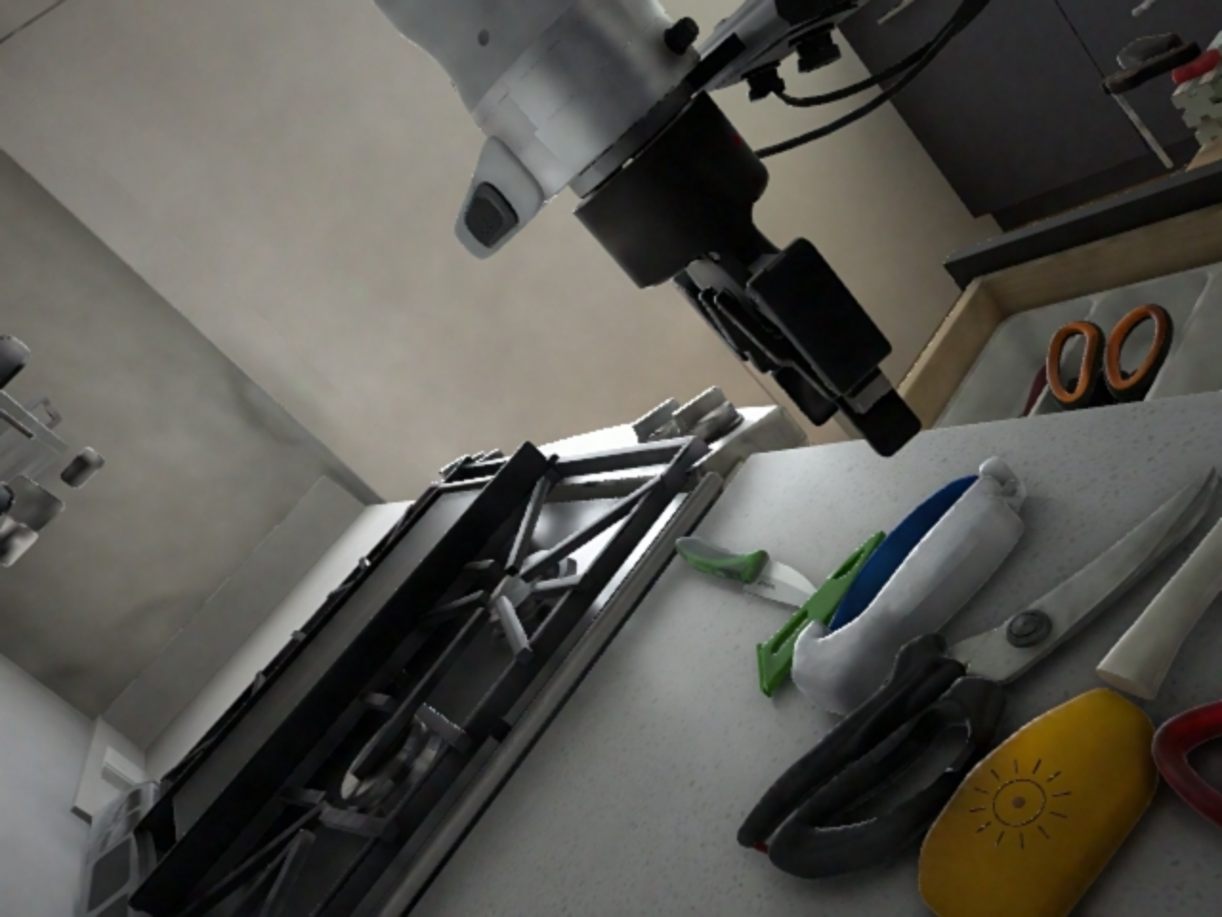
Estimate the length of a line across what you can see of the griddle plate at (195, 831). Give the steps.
True size ≈ 55.4 cm
Opposite edges: (137, 884), (533, 445)
Apparent size = √((533 − 137)² + (884 − 445)²) = 591 px
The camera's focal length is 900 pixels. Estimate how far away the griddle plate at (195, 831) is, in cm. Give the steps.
Distance from the camera = focal length × true size ÷ apparent size = 900 × 55.4 ÷ 591 = 84.4 cm
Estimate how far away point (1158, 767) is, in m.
0.293
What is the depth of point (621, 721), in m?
0.567
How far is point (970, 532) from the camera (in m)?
0.423
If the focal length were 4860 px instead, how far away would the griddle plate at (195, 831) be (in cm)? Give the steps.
Distance from the camera = focal length × true size ÷ apparent size = 4860 × 55.4 ÷ 591 = 455.6 cm
